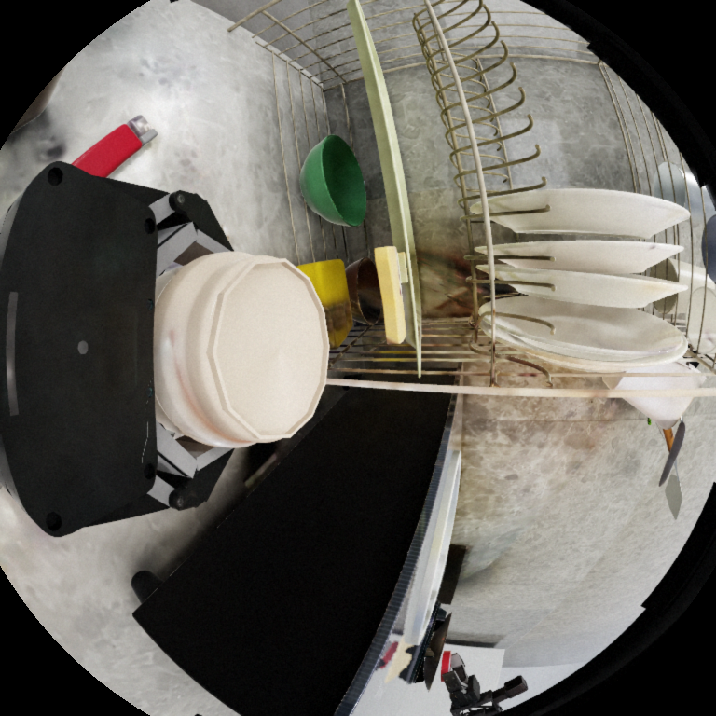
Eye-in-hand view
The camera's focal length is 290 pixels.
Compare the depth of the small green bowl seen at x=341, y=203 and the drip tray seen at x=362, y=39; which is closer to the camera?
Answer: the drip tray
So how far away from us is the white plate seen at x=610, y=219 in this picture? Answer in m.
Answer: about 0.13 m
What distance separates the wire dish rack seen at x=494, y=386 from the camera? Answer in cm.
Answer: about 19 cm
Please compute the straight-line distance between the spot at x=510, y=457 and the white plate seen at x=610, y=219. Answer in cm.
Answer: about 43 cm
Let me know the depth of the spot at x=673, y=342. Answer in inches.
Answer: about 5 in
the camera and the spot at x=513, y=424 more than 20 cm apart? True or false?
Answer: true
